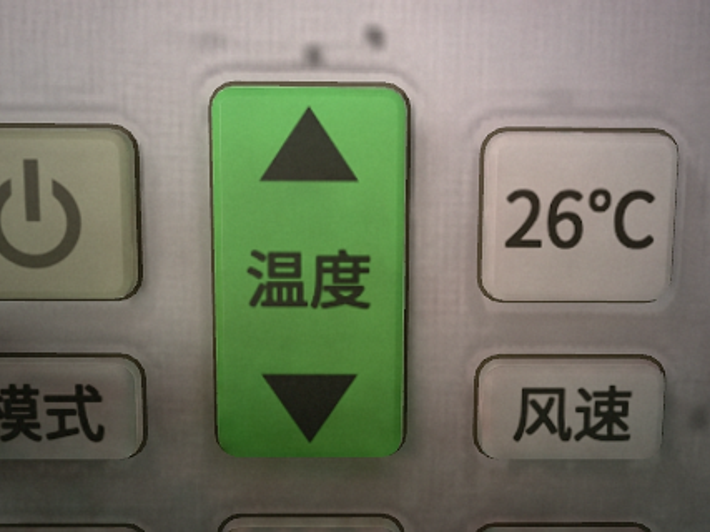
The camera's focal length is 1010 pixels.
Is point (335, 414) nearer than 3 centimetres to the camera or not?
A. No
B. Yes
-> A
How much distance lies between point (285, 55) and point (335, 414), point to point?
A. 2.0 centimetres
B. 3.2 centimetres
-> A
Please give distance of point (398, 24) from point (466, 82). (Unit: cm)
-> 0.5 centimetres
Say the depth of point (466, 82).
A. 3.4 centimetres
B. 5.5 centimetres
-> B
